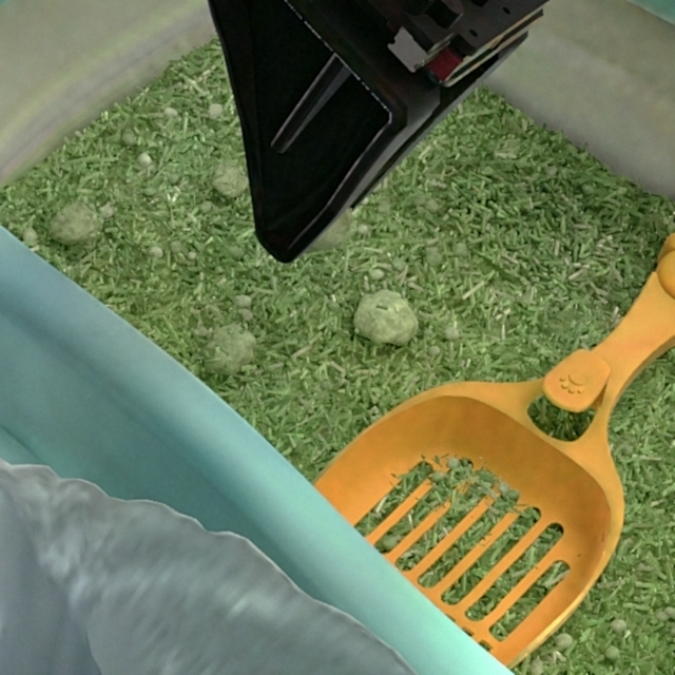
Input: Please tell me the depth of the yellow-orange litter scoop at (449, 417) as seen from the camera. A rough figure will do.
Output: 73 centimeters
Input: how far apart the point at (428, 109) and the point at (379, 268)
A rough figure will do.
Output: 31 centimeters
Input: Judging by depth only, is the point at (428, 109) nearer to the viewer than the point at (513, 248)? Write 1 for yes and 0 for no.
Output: 1
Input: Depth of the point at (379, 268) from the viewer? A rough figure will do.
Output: 79 centimeters
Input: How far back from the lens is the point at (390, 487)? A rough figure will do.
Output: 73 centimeters
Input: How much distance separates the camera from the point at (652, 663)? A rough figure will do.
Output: 70 centimeters
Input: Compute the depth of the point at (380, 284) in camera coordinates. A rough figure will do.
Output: 79 centimeters
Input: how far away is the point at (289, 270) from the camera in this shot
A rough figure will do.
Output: 79 centimeters
